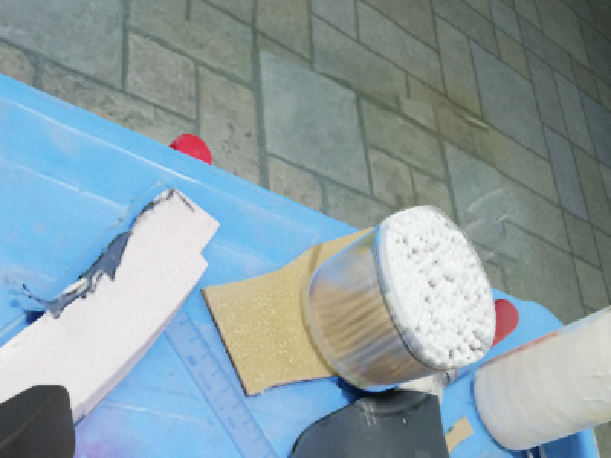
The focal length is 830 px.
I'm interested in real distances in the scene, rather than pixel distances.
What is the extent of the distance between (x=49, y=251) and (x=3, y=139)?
0.06 meters

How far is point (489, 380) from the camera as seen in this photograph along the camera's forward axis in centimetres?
55.2

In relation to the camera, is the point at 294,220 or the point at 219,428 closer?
the point at 219,428

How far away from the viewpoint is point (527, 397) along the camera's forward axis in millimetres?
528

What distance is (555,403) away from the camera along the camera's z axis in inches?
20.35

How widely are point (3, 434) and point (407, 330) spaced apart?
34.9 cm

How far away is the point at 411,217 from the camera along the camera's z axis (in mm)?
468

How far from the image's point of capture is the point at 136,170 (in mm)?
451

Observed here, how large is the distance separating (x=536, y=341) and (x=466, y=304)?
0.10 m

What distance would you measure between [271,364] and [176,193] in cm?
10.5

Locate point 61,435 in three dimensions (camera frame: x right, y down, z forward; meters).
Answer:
(-0.031, 0.027, 0.109)

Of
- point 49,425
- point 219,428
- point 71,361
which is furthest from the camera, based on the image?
point 219,428

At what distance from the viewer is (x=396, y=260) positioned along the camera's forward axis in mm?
444

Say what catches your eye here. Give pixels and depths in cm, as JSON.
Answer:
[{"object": "clear ruler", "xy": [231, 405], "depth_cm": 42.1}, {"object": "tan speckled sheet", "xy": [277, 345], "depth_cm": 45.8}, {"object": "white plastic glue bottle", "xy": [558, 377], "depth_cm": 51.3}]

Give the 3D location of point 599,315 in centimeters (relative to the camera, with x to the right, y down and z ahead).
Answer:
(18.5, 5.4, 51.0)

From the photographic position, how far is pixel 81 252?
0.41m

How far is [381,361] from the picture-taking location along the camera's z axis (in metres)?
0.45

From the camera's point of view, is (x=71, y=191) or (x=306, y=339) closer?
(x=71, y=191)
